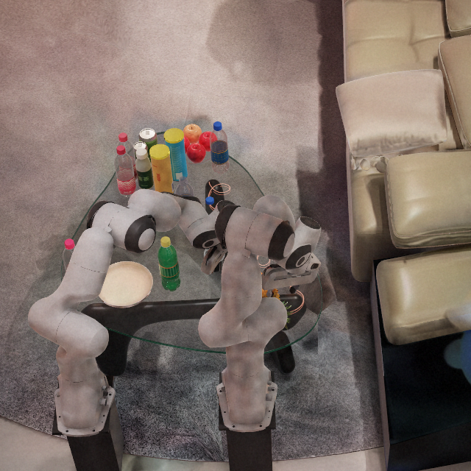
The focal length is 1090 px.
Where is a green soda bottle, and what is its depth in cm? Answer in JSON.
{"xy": [171, 280], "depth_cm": 357.2}
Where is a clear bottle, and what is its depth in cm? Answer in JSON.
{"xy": [128, 179], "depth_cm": 385.7}
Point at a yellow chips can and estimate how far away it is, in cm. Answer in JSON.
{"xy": [165, 166], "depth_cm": 381.2}
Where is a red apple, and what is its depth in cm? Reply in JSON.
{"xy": [196, 150], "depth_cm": 397.4}
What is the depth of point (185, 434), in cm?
368.9
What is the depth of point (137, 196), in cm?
314.8
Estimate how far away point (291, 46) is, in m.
5.07
